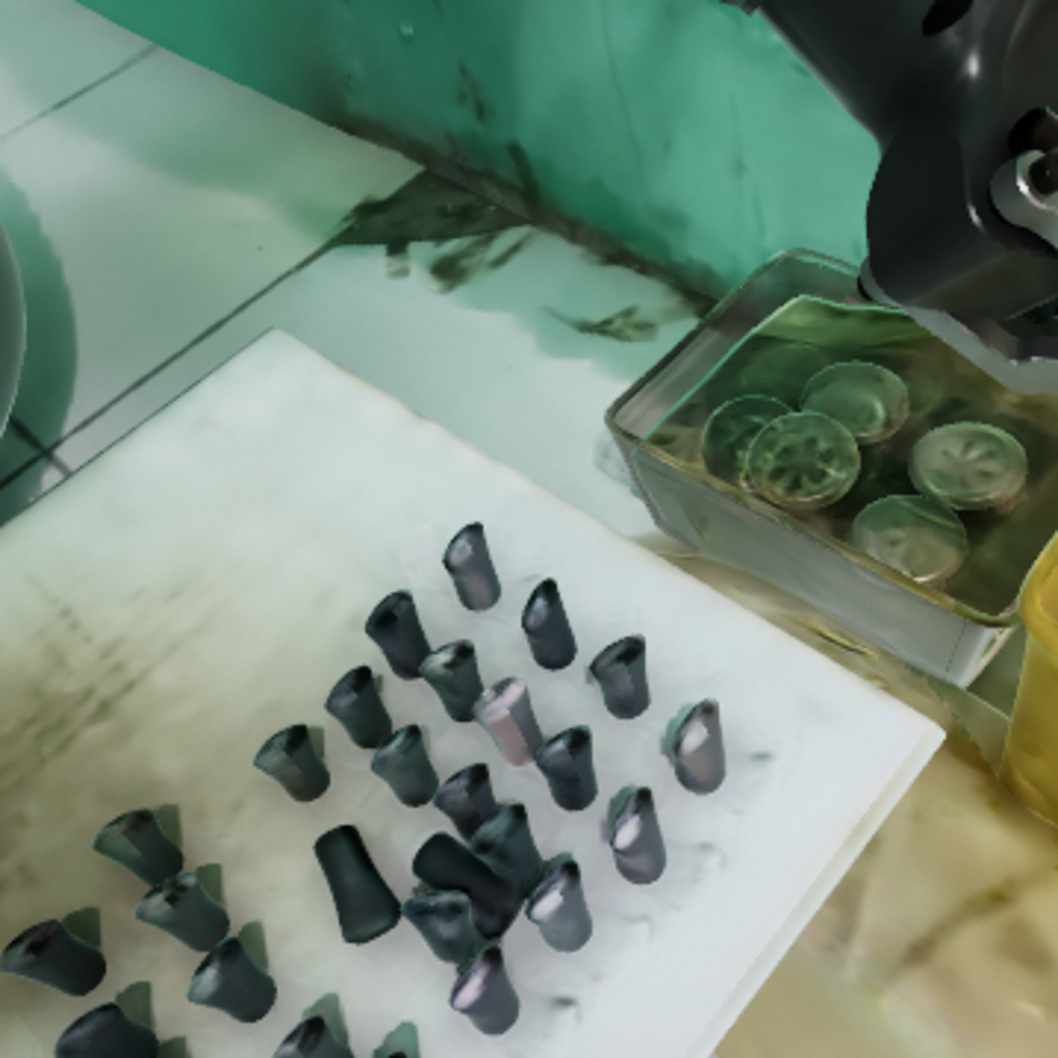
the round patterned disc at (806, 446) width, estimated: 1.5 in
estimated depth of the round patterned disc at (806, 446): 14.6 in
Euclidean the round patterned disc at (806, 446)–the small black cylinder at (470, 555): 6.5 in
